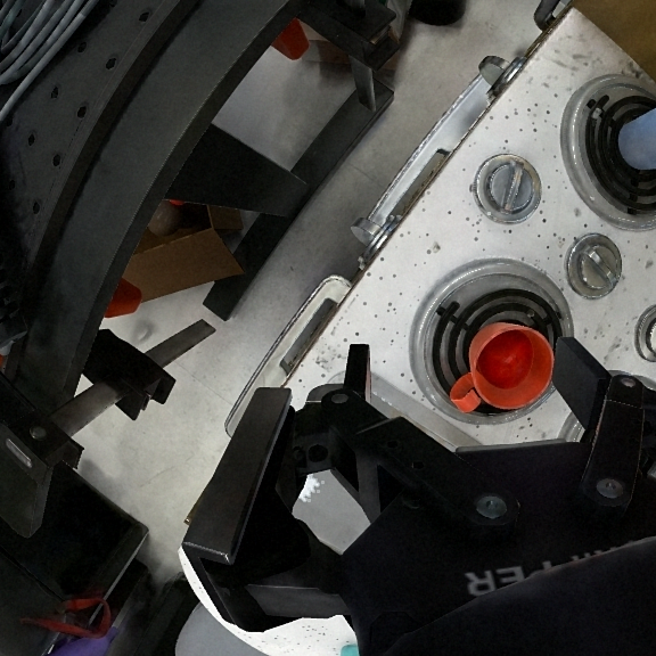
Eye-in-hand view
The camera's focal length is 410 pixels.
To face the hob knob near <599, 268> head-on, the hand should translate 133 mm to the right and 4 mm up.
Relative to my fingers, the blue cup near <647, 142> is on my right.
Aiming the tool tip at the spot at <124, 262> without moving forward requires 158 mm to the left and 36 mm up.
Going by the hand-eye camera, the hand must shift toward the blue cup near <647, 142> up.
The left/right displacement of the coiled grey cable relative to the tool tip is 189 mm to the left.
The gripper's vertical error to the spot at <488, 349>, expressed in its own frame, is 42 mm down.
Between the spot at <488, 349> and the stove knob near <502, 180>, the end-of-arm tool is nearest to the spot at <488, 349>.
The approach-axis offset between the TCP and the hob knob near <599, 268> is 126 mm.
